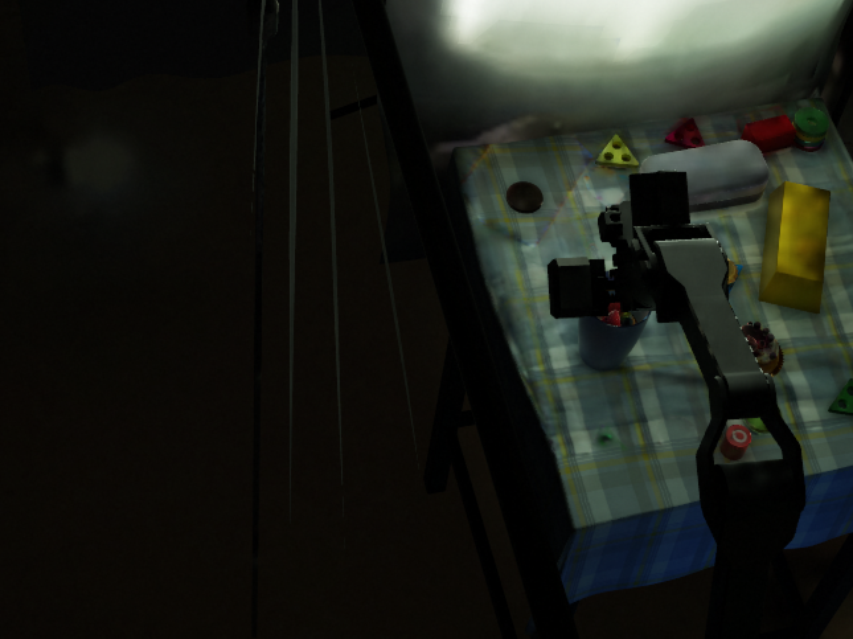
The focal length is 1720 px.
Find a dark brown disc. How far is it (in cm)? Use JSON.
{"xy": [528, 197], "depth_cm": 205.8}
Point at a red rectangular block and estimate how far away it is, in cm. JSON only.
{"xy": [770, 132], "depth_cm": 213.6}
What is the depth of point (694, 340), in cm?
153.3
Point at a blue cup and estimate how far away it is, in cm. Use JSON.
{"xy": [602, 349], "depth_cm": 188.2}
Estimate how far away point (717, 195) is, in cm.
206.2
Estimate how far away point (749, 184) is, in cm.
207.3
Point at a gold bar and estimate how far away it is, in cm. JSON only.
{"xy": [782, 273], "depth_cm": 199.0}
